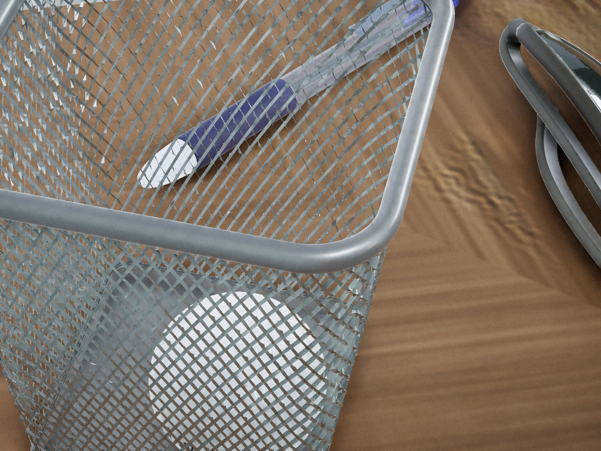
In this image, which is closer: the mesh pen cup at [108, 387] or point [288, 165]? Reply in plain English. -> The mesh pen cup at [108, 387] is closest.
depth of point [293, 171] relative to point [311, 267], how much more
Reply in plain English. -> Point [293, 171] is 176 mm farther back.
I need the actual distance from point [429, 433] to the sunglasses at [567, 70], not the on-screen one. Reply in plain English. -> The distance is about 118 mm.
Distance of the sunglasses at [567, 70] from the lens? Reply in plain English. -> About 463 mm.
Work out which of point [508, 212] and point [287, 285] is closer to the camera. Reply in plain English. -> Point [287, 285].
